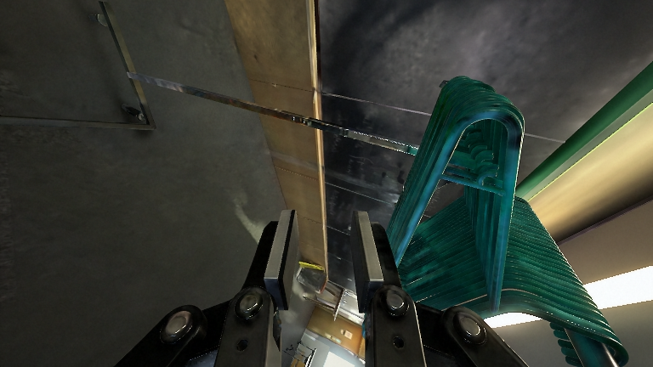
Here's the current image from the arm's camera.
**Question:** So how far away from us is the teal hanger at [511, 123] in this picture?
**Answer:** 5.8 inches

**Question:** Could you figure out which of the point at [385, 253] and the point at [474, 160] is farther away?
**Answer:** the point at [474, 160]

**Question:** Would you say the clothes rack at [107, 13] is behind the point at [474, 234], depth-wise, from the camera's view?
**Answer:** yes

**Question:** Is the point at [235, 363] out past 3 inches from the camera?
**Answer:** no

**Question:** Would you say the point at [281, 222] is behind the point at [603, 110], depth-wise, from the camera's view?
**Answer:** no

